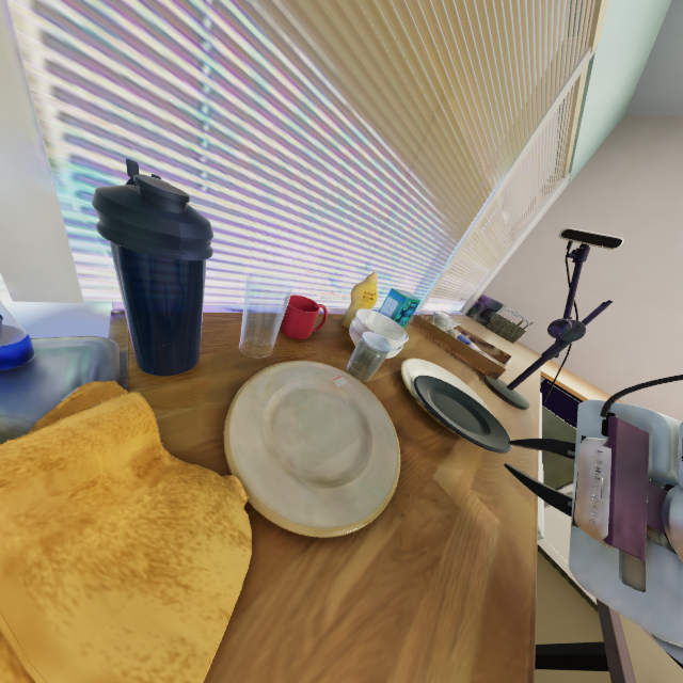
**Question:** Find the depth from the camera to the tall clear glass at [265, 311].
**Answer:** approximately 0.321 metres

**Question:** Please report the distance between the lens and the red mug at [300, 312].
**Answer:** approximately 0.431 metres

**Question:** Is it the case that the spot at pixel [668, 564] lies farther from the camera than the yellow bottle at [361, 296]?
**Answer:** no

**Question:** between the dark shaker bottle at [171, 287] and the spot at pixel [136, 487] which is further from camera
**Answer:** the dark shaker bottle at [171, 287]

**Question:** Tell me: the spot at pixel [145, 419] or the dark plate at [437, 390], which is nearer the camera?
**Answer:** the spot at pixel [145, 419]

